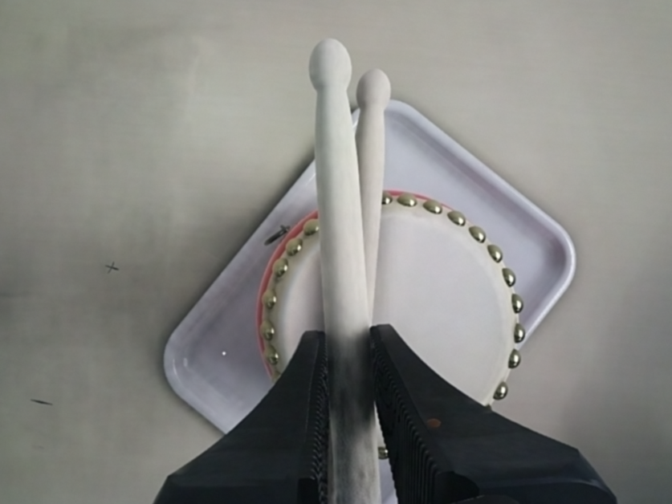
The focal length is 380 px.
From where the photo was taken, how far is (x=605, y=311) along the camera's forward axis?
0.28 m

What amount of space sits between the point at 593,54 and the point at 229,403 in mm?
374

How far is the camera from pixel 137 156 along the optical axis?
0.925ft

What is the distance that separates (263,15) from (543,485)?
326 millimetres

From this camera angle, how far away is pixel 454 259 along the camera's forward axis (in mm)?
170

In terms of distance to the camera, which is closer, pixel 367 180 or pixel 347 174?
pixel 347 174

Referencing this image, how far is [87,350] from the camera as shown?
27.6 cm

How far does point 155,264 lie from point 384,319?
19.1 centimetres

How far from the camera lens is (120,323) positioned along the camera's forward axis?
27.7 cm

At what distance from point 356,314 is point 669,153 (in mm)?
311

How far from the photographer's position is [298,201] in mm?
272

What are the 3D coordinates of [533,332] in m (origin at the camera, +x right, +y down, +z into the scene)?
(0.145, 0.060, 0.280)

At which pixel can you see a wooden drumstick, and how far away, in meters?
(356, 346), 0.116 meters

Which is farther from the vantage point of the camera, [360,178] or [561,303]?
[561,303]

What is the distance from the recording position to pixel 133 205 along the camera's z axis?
0.28 meters

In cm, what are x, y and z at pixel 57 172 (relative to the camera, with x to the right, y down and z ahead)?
(-20.6, -5.9, 28.1)

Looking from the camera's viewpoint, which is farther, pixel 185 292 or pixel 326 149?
pixel 185 292

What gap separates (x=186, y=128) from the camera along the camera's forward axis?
0.930 ft
